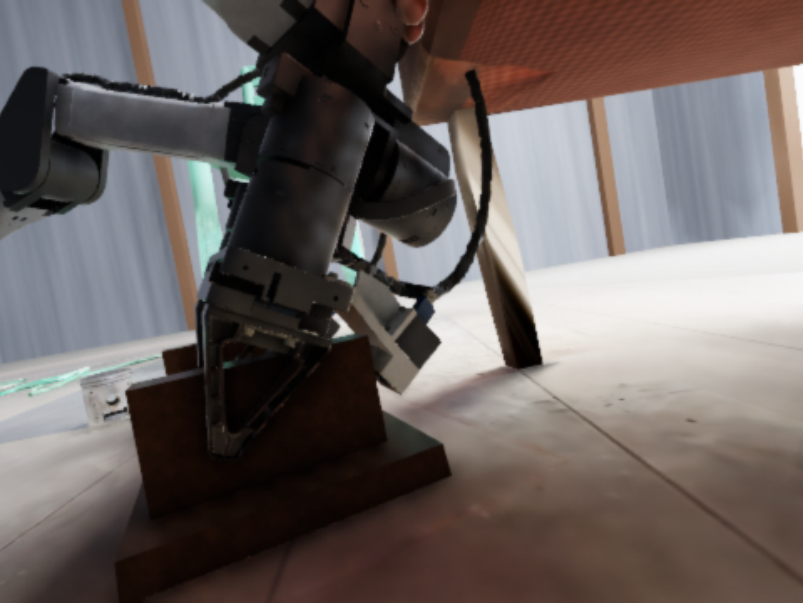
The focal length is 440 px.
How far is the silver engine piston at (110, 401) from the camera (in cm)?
50.9
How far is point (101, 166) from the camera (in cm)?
50.6
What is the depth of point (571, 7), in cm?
28.0
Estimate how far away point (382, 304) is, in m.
0.279
